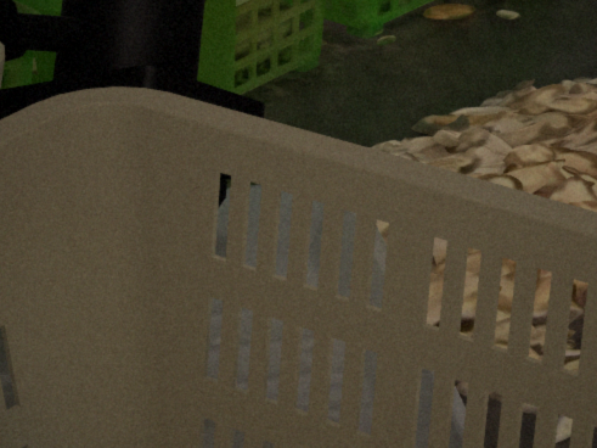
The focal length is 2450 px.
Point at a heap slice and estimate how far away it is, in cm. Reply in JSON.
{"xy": [463, 145], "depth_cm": 115.1}
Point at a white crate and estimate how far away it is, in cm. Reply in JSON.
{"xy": [67, 304], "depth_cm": 77.8}
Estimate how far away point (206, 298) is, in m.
0.772
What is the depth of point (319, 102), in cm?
124.5
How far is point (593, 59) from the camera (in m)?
1.294
